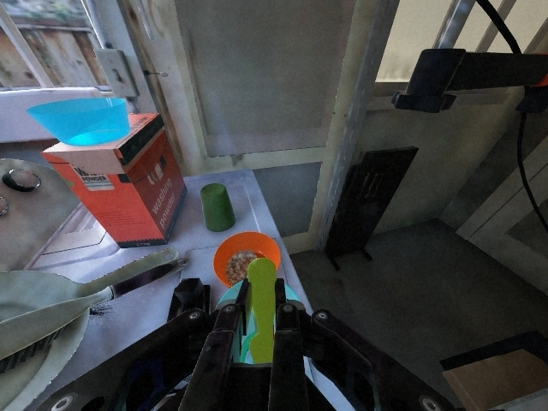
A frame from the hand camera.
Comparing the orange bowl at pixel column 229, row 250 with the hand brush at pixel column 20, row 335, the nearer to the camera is the hand brush.
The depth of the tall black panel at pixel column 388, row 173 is 103 cm.
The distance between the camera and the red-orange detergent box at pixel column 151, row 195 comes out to 36 cm.
